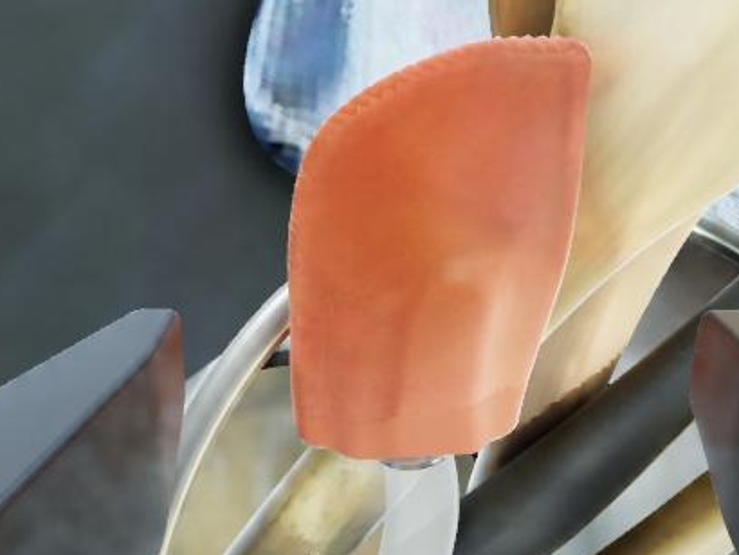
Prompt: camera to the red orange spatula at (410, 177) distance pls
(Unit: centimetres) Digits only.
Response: 11.9

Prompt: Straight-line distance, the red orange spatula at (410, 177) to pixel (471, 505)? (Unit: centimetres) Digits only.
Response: 9.9

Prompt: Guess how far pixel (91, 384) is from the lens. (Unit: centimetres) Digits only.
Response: 8.6

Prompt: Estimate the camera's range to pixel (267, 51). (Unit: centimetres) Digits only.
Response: 31.0

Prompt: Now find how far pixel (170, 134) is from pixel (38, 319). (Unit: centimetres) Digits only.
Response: 6.3

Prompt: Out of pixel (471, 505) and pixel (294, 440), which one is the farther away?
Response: pixel (294, 440)

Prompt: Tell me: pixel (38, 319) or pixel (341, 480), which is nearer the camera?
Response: pixel (341, 480)

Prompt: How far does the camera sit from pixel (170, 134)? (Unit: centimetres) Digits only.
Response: 30.9

